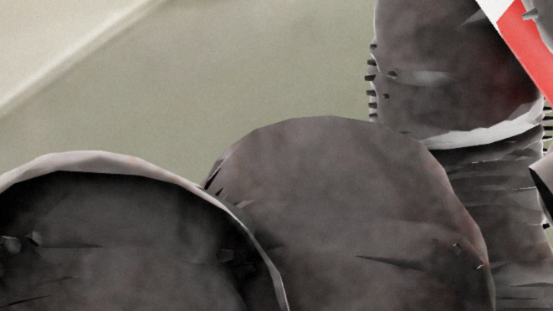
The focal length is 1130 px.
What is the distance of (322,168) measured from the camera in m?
0.074

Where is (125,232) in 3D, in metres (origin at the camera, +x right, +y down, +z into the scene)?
(-0.009, 0.004, 0.066)

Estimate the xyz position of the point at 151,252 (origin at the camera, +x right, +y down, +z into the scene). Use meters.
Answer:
(-0.007, 0.006, 0.066)

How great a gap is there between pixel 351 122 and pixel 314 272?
13 mm

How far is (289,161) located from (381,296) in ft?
0.039

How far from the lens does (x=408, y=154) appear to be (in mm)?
77

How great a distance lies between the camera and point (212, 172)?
0.081 m

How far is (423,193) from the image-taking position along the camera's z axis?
0.074m

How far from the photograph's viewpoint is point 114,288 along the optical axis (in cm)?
6.4

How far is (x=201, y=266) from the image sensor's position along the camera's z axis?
0.220ft

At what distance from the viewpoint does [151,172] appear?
66 mm

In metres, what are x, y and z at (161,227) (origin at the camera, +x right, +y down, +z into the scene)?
(-0.007, 0.004, 0.067)

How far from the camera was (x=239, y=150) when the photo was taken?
0.079 m

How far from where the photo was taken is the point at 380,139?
7.7cm

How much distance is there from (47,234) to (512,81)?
2.72 inches
